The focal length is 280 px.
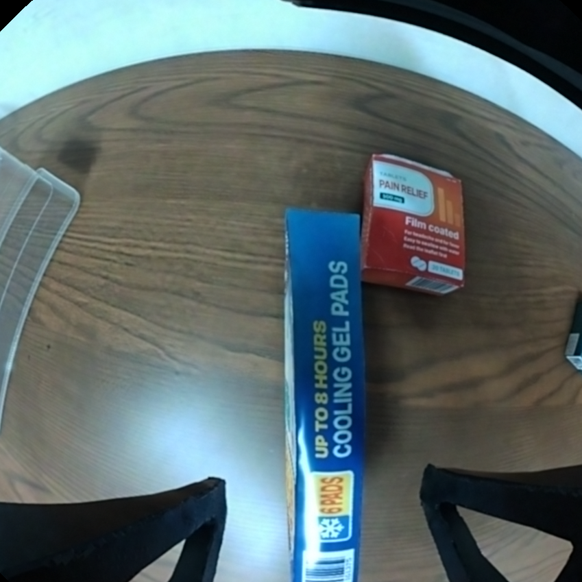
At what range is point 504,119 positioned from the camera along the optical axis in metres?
0.222

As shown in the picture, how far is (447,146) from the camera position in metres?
0.210

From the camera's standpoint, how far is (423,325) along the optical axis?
0.181m

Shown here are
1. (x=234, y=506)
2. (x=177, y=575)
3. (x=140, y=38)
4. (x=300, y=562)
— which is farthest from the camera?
(x=140, y=38)

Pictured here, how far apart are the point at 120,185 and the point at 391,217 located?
0.752 feet

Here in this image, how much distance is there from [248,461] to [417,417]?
124mm

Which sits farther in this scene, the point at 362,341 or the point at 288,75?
the point at 288,75

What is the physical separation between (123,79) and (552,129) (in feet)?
1.922

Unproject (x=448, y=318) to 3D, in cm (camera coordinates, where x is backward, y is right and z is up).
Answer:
(-18.1, 11.7, -1.9)

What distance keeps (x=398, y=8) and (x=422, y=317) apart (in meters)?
0.191

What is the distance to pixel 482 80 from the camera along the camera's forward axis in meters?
0.204

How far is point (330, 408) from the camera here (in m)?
0.073

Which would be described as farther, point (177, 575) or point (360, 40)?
point (360, 40)

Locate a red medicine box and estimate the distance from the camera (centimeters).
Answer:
[427, 245], 15.3 centimeters

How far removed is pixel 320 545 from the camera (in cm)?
6.4

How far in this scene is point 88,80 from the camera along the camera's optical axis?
0.832 feet

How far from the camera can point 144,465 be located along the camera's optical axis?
0.540ft

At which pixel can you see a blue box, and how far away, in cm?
(324, 264), 8.1 cm

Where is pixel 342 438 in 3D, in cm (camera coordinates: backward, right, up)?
(-7.2, 1.5, -4.3)
